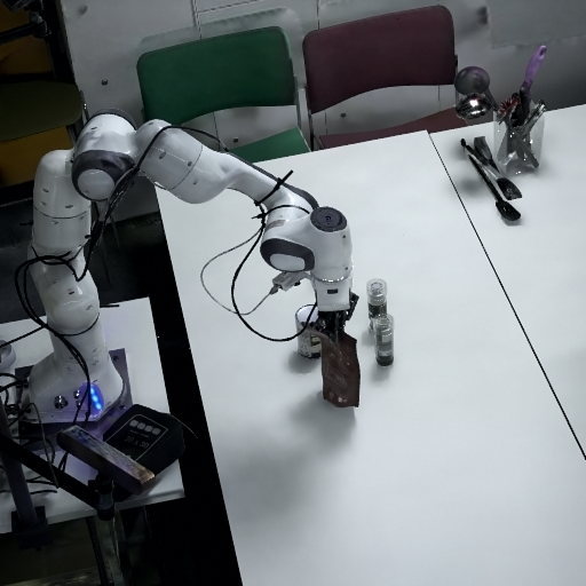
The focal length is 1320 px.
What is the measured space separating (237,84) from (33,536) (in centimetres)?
177.5

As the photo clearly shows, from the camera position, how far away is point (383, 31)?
3.960 metres

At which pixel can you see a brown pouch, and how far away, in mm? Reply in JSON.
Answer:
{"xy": [334, 380], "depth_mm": 2847}

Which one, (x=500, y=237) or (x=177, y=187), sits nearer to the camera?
(x=177, y=187)

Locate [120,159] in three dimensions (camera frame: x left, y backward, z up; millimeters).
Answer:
(315, -2412, 244)

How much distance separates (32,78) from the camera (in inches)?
163.80

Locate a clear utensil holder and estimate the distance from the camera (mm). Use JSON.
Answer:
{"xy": [511, 144], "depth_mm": 3340}

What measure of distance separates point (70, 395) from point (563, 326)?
1.123m

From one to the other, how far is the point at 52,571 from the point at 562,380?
3.994 ft

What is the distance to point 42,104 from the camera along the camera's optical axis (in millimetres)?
4030

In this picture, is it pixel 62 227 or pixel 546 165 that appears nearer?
pixel 62 227

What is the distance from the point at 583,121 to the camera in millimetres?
3563

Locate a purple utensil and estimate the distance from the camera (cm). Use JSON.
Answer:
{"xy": [536, 65], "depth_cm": 332.5}

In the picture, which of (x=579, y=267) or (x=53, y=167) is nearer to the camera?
(x=53, y=167)

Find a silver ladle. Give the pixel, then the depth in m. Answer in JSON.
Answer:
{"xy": [475, 103], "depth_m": 3.216}

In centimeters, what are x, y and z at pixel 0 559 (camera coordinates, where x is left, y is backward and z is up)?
(66.6, -300.5, -60.6)

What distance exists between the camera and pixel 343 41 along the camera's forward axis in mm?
3941

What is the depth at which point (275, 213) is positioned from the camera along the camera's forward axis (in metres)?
2.603

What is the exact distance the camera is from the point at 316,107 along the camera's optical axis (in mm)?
4034

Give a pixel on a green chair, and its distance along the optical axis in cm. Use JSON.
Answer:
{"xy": [171, 79], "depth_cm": 394.4}

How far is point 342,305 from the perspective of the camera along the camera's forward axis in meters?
2.585

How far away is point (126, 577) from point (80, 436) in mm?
1390
